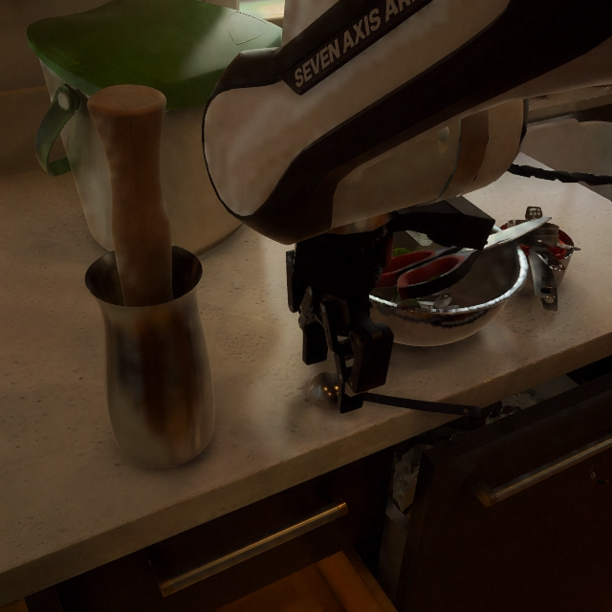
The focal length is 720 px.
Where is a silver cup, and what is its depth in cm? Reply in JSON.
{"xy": [173, 427], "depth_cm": 53.9}
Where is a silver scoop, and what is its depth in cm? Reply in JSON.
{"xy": [448, 407], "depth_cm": 62.7}
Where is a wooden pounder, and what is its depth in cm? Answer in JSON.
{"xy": [141, 259], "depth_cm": 47.7}
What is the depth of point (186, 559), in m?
0.614
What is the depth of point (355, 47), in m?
0.268
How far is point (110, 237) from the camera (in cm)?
79.3
